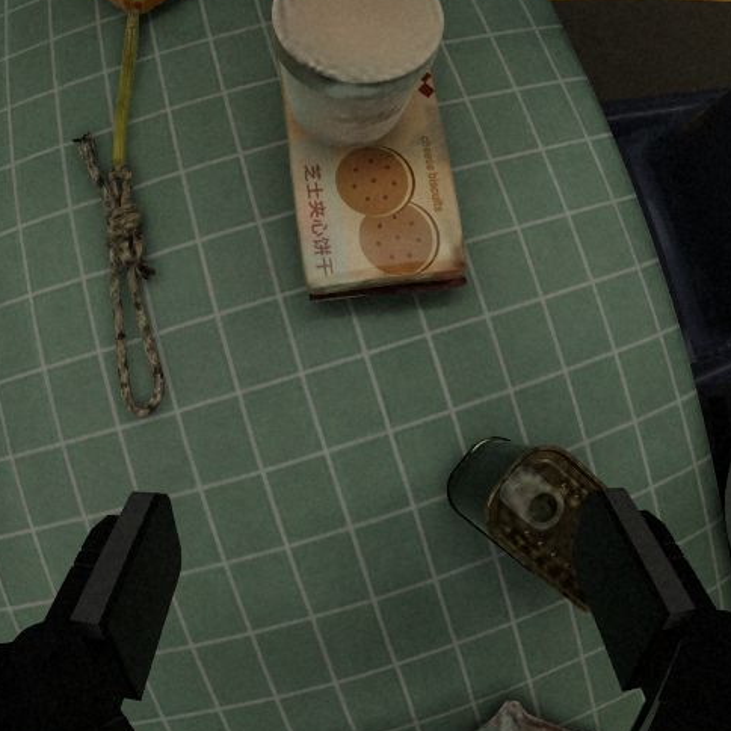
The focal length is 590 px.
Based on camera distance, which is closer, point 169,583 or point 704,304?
point 169,583

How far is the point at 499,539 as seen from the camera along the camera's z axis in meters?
0.258

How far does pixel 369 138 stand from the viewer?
293 millimetres

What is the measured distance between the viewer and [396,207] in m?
0.303

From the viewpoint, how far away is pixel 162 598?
0.344 ft

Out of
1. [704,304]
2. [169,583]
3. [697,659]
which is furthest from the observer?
[704,304]

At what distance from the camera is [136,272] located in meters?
0.329

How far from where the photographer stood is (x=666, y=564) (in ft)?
0.295

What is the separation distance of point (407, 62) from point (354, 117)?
0.043 m

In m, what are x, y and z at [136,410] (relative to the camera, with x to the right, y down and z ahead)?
(-0.133, 0.027, 0.325)

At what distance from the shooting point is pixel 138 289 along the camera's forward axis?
33.0 centimetres

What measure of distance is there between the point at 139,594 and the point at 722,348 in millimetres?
585

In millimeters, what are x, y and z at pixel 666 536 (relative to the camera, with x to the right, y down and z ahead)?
(59, 34, 102)

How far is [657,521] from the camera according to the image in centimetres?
10.6

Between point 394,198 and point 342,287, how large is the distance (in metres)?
0.056

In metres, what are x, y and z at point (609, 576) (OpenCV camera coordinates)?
(0.046, 0.041, 0.101)

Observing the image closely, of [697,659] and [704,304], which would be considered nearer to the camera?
[697,659]

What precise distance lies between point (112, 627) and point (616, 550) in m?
0.087

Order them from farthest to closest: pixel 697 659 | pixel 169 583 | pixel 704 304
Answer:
pixel 704 304
pixel 169 583
pixel 697 659

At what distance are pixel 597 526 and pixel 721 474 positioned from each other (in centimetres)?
32.6

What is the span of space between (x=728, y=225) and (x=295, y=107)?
40.5 centimetres

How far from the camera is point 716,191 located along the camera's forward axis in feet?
1.488
